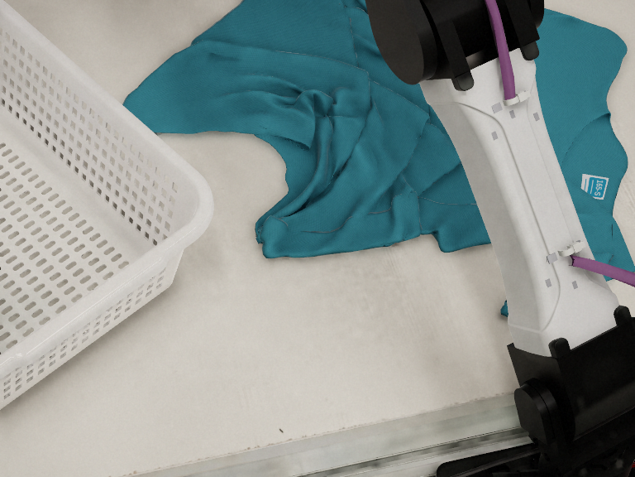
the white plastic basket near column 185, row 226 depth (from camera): 43.8 inches.
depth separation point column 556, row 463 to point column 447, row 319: 7.0 inches.
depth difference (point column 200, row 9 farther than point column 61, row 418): 10.1 inches.
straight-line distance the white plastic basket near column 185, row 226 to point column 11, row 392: 7.0 inches.
